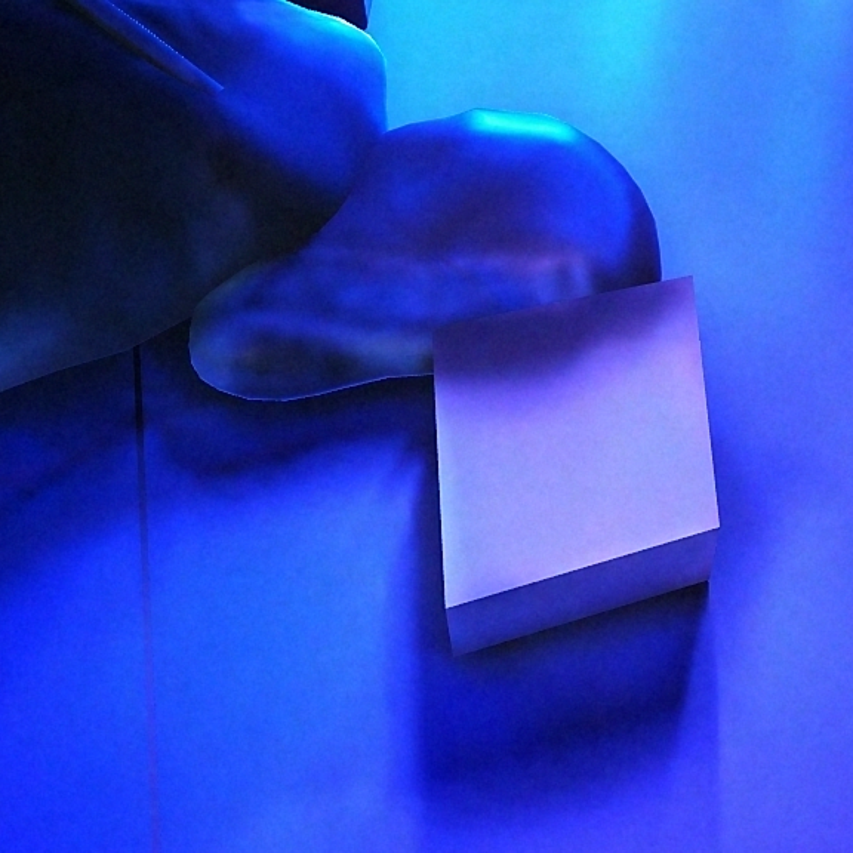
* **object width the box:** 0.083 meters
